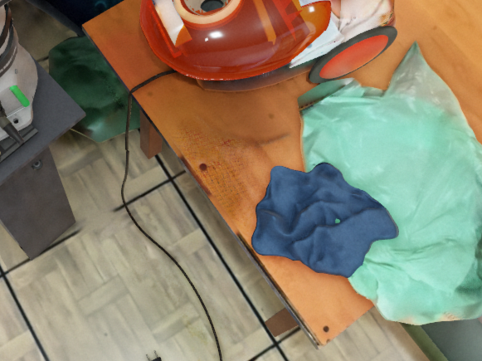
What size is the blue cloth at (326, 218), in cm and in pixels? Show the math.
True span ~ 18.0 cm
Edges: (263, 198), (389, 239)
Span in the image = sqrt((389 - 263)**2 + (239 - 198)**2) = 133 px
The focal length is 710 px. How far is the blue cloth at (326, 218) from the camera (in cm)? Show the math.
Depth = focal length * true span / span in the image = 710 * 18.0 / 133 = 96.1 cm
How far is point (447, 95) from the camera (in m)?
1.067
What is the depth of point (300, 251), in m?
0.965
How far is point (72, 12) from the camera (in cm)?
177.6
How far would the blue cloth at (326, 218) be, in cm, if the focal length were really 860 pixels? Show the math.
Depth = focal length * true span / span in the image = 860 * 18.0 / 133 = 116.4 cm
